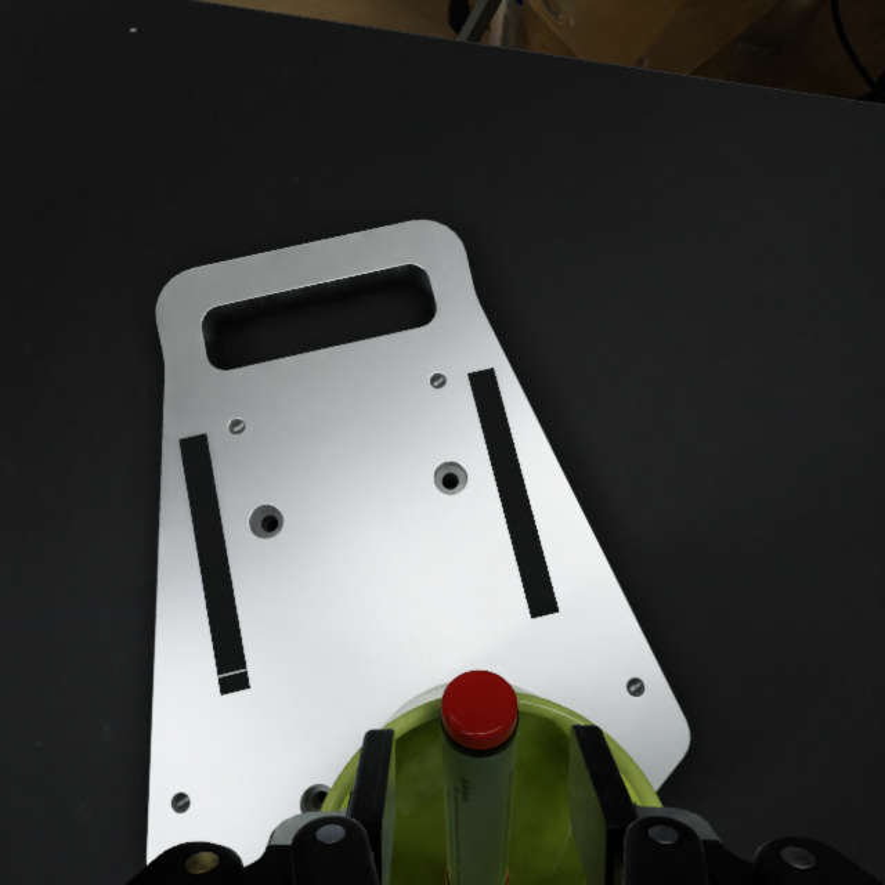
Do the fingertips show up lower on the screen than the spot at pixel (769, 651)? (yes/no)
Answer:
Yes.
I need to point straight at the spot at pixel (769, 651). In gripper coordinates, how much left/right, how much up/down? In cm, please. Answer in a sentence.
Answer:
Move the gripper 11.6 centimetres to the right and 2.4 centimetres down.
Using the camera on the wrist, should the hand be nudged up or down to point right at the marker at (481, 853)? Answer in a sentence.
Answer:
The gripper, to aim squarely at the marker at (481, 853), must move in the image down.
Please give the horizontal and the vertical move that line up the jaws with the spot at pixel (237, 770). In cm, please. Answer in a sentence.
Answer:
In the plane normal to the approach direction, the tool must move to align with the spot at pixel (237, 770) by 7.9 centimetres to the left and 5.5 centimetres down.
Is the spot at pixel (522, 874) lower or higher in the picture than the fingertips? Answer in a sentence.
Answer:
In the picture, the spot at pixel (522, 874) appears lower than the fingertips.
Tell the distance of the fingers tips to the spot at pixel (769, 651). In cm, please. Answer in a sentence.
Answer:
The spot at pixel (769, 651) lies roughly 17.5 centimetres from the fingertips.
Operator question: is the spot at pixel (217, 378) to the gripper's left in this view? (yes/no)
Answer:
Yes.
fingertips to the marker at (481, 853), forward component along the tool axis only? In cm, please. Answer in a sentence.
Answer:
In the gripper's forward direction, the gap from the tips to the marker at (481, 853) measures 2.4 centimetres.
